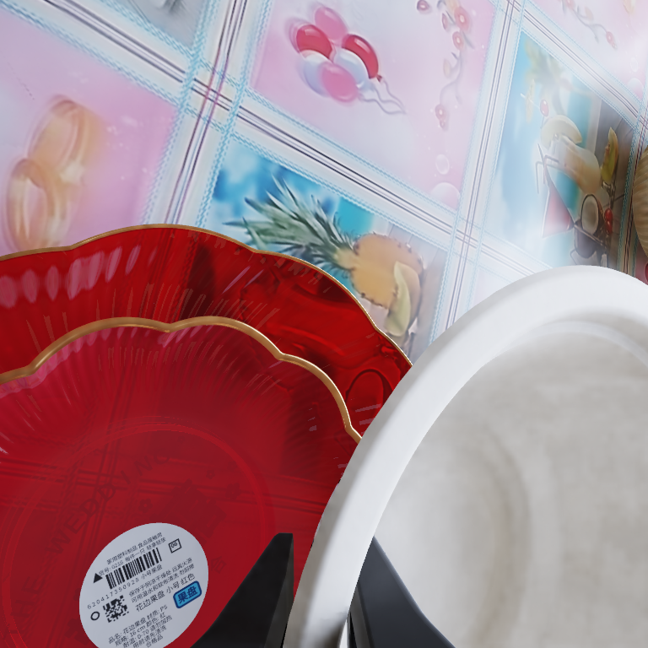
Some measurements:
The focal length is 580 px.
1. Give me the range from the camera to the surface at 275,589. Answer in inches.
3 inches
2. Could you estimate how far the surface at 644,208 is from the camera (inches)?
15 inches
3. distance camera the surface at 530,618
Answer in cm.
15 centimetres
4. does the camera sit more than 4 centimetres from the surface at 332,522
yes
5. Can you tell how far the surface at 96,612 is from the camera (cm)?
19 centimetres
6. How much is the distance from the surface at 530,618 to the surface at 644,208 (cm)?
31 centimetres
